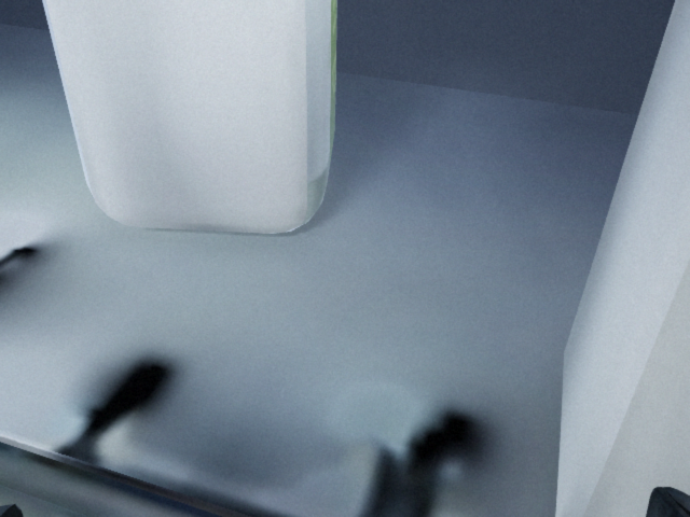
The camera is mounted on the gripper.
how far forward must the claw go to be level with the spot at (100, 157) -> Around 13.1 centimeters
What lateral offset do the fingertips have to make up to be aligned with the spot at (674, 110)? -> Right 5.6 centimeters
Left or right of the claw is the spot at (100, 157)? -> Left
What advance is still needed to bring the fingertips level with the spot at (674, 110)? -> Around 3.0 centimeters
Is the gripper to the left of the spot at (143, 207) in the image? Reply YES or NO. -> NO
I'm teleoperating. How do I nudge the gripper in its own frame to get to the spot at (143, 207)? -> Left 6.6 centimeters / up 1.3 centimeters / forward 13.4 centimeters
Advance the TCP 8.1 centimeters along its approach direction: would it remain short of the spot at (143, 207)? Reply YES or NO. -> YES
